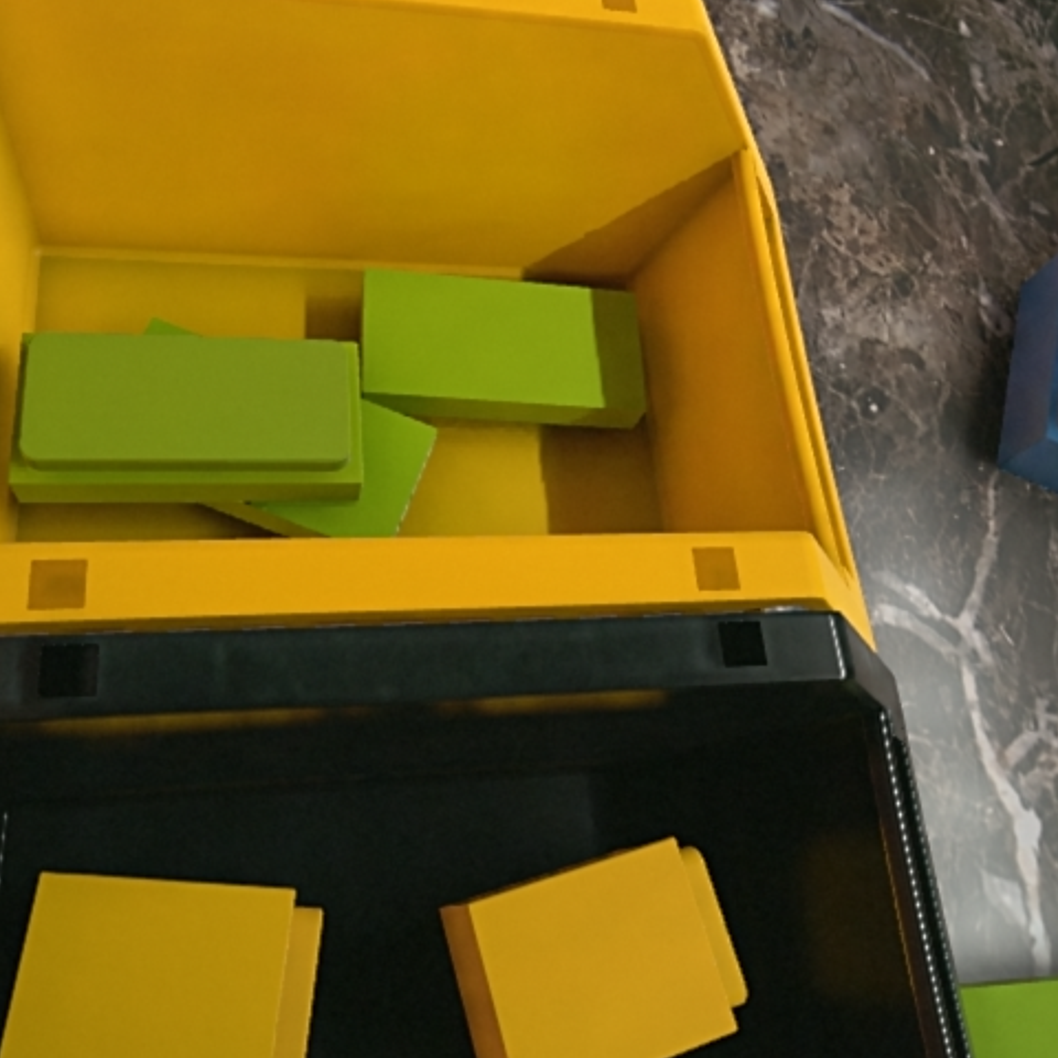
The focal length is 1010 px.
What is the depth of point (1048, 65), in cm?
33.0
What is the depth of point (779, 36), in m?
0.307
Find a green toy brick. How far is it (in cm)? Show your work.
Pixel: (455, 320)
Edge pixels: (361, 338), (640, 363)
Span in the image = √((640 − 361)² + (363 − 338)²) = 280 px
Physical span ≈ 6.3 cm
Depth = focal length × physical span / span in the image = 1010 × 6.3 / 280 = 22.7 cm
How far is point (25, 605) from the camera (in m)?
0.123
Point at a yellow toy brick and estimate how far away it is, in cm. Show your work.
Pixel: (150, 992)
Edge pixels: (13, 990), (310, 1011)
Span in the image = √((310 − 13)² + (1011 − 990)²) = 298 px
Physical span ≈ 4.3 cm
Depth = focal length × physical span / span in the image = 1010 × 4.3 / 298 = 14.6 cm
